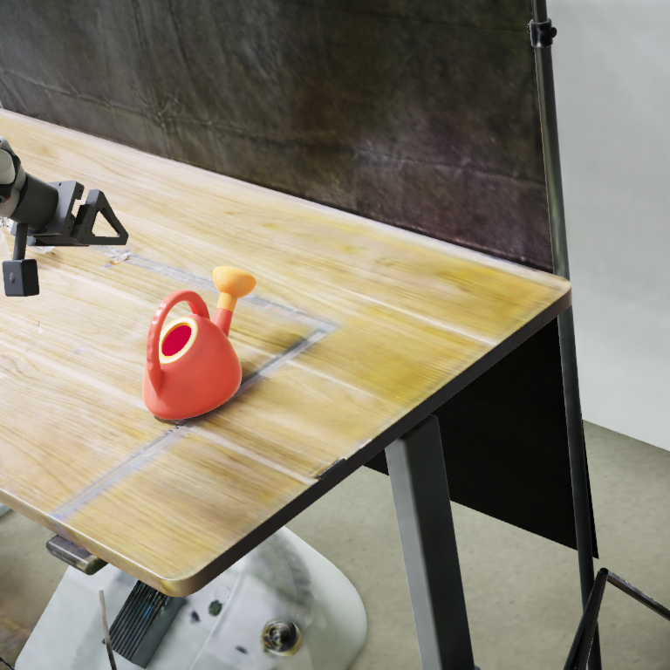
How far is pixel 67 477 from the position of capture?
2079 mm

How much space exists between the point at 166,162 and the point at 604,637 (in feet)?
3.640

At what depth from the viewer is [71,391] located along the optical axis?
7.373 feet

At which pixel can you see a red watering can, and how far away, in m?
(185,389), 2.125 m

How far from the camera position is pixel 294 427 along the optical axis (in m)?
2.095

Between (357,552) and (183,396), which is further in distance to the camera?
(357,552)

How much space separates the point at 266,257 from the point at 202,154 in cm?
36.5

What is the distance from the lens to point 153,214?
265.5 cm

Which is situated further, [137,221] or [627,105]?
[627,105]

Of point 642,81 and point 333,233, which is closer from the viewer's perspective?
point 333,233

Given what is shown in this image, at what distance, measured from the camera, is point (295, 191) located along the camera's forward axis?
2651 mm

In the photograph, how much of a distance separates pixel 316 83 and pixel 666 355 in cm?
107.6

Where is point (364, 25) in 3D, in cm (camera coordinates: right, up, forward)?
(4.1, 43.4, 239.5)

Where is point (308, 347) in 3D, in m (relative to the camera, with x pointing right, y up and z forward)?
(-0.035, -0.017, 2.249)

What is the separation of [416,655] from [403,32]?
1172 mm

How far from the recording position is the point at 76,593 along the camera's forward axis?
312.2 centimetres

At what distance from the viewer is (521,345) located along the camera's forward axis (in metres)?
2.472

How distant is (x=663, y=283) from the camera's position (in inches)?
124.91
